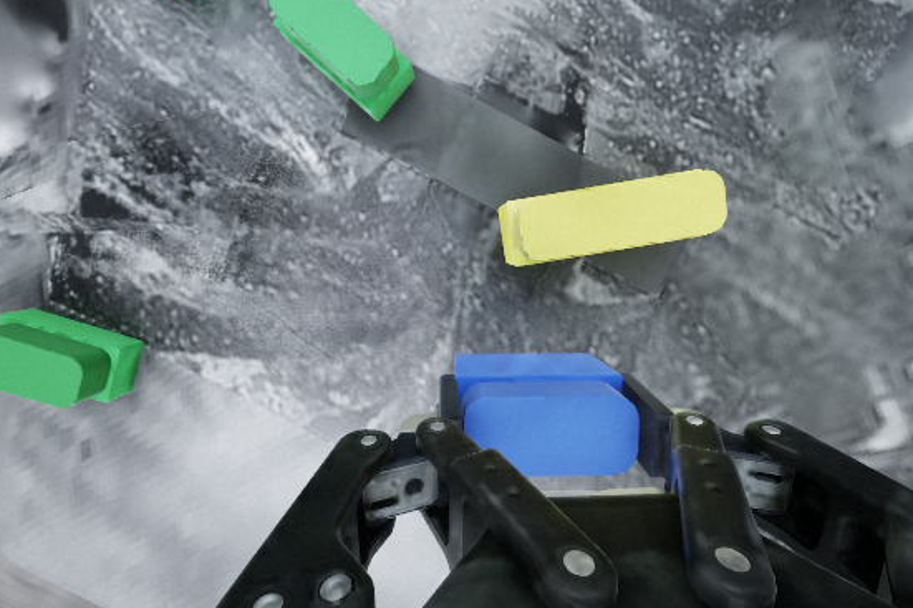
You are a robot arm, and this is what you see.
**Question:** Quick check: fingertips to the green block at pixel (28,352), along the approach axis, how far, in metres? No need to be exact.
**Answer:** 0.04

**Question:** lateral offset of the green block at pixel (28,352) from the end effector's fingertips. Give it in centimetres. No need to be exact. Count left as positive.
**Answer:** 24

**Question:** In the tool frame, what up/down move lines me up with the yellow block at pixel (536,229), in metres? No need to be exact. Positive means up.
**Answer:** 0.06

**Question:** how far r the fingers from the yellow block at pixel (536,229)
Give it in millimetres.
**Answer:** 68

